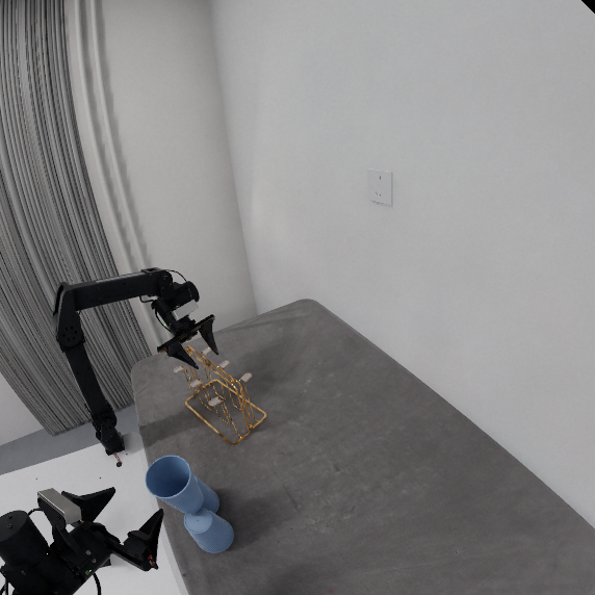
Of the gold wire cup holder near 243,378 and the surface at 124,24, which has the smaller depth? The gold wire cup holder near 243,378 sits closer.
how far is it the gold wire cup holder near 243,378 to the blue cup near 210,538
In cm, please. The distance is about 37.0 cm.
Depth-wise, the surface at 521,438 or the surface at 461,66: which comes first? The surface at 461,66 is closer to the camera.
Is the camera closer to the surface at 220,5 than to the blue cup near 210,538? No.
